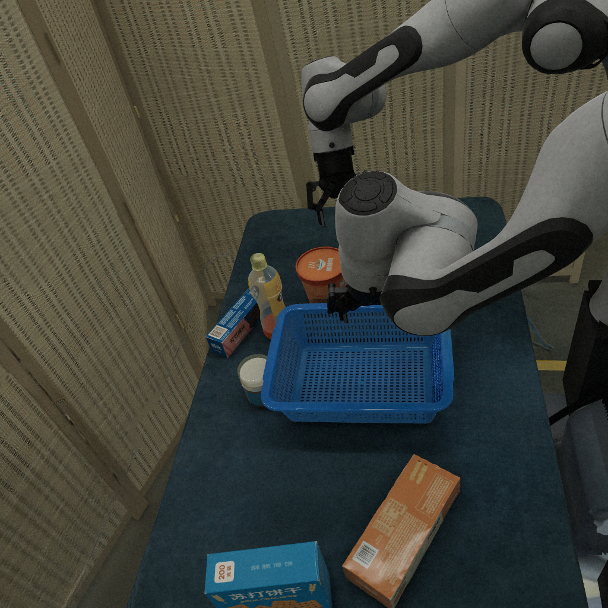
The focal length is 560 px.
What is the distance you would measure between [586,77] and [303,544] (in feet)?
5.304

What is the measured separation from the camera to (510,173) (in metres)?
1.955

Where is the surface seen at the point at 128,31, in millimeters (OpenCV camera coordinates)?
(-542, -841, 1727)

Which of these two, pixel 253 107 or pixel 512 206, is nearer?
pixel 253 107

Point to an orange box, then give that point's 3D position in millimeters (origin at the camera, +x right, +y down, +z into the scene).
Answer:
(392, 530), at (139, 358, 884)

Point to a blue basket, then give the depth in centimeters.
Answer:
(438, 342), 111.2 centimeters

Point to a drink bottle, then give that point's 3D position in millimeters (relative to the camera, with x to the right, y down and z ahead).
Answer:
(269, 303), at (-75, -2, 1208)

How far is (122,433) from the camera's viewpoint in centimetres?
171.6

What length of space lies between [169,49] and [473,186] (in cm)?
111.9

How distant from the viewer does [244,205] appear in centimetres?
209.6

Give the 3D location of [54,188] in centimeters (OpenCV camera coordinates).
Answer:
(-59.6, -27.6, 133.8)

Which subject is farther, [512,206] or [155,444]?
[512,206]

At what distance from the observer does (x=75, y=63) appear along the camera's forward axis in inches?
55.27

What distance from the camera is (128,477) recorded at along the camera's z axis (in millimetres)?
1779

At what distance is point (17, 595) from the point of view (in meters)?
1.436

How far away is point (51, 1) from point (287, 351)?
1003 millimetres

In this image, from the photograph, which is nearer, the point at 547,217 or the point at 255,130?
the point at 547,217

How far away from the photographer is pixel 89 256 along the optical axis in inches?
58.06

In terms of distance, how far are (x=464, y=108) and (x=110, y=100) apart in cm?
109.3

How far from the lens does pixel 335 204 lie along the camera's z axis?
203.4 cm
